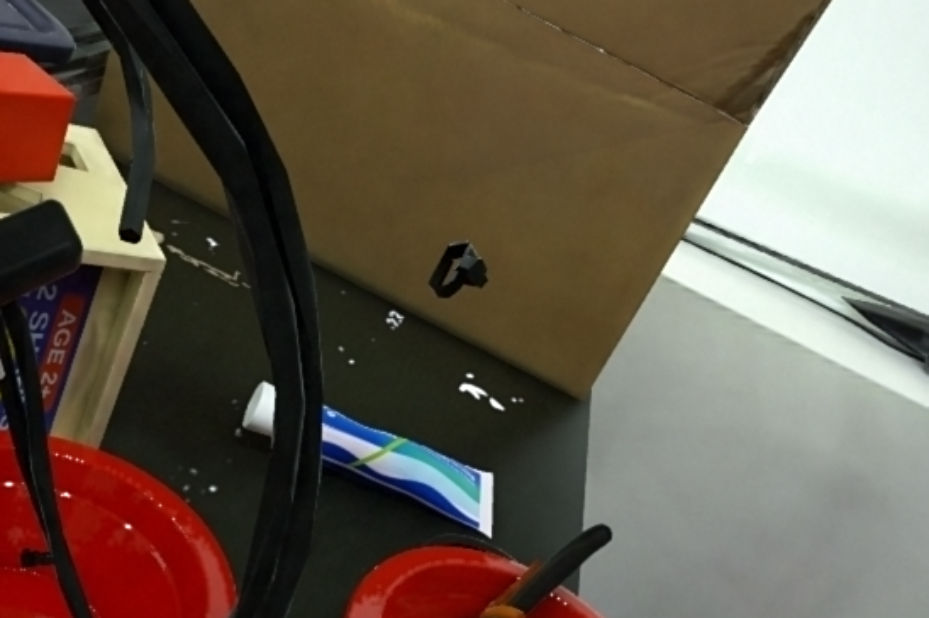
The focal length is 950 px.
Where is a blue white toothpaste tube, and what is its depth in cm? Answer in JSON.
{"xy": [417, 468], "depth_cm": 60.1}
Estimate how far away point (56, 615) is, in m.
0.429
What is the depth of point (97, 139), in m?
0.531
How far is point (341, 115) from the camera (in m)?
0.798
